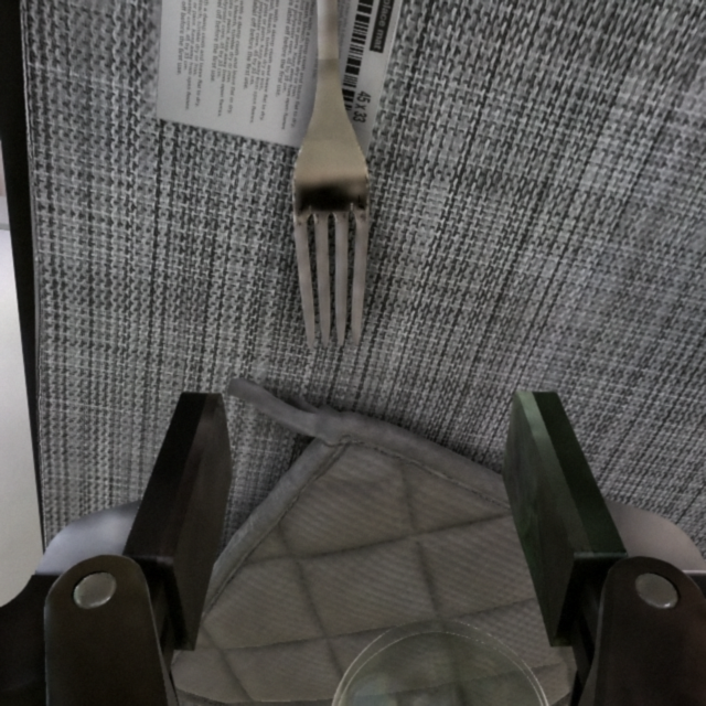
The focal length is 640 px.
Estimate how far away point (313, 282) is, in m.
0.211
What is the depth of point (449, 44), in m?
0.173
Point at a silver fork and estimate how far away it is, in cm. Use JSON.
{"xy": [332, 179], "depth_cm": 19.0}
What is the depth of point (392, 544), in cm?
26.4
